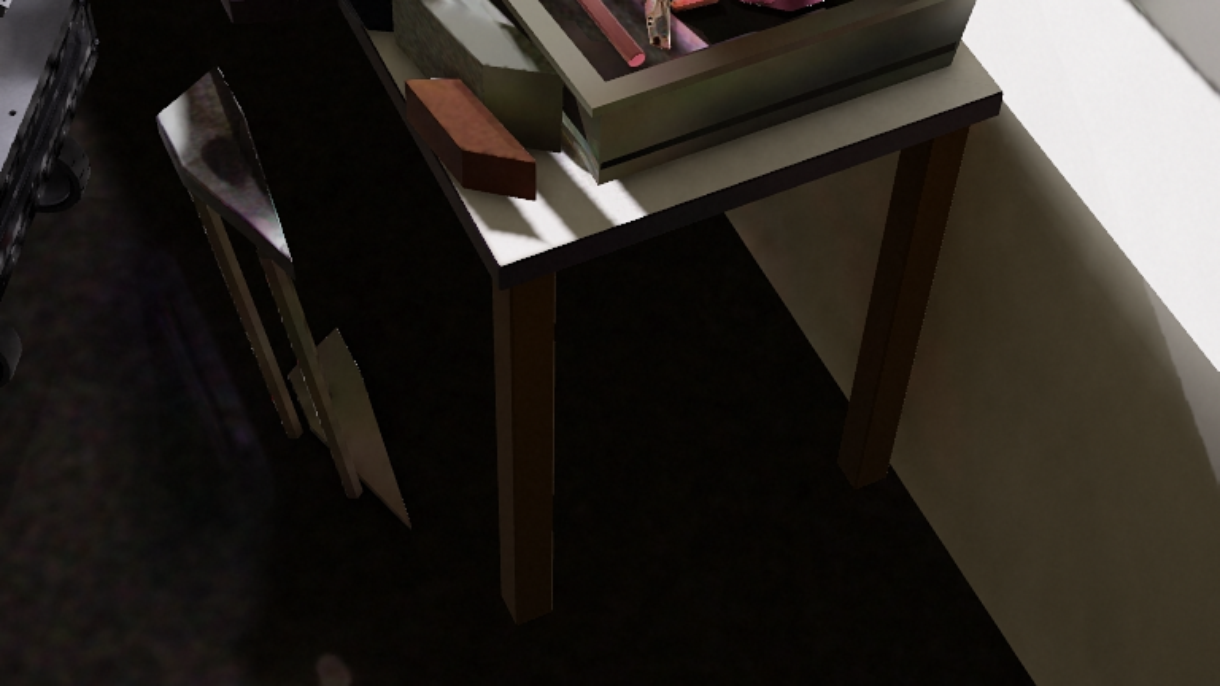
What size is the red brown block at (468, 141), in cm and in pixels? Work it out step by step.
Physical size ≈ 16.3 cm
Edge pixels: (411, 79), (523, 200)
Apparent size = √((523 - 411)² + (200 - 79)²) = 165 px
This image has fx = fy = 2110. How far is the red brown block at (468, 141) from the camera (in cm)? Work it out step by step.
Depth = focal length · physical size / apparent size = 2110 · 16.3 / 165 = 208.4 cm
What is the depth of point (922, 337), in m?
2.540
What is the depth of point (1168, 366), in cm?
204.0
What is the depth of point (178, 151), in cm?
231.4
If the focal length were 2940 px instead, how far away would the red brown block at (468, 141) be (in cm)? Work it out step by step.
Depth = focal length · physical size / apparent size = 2940 · 16.3 / 165 = 290.4 cm
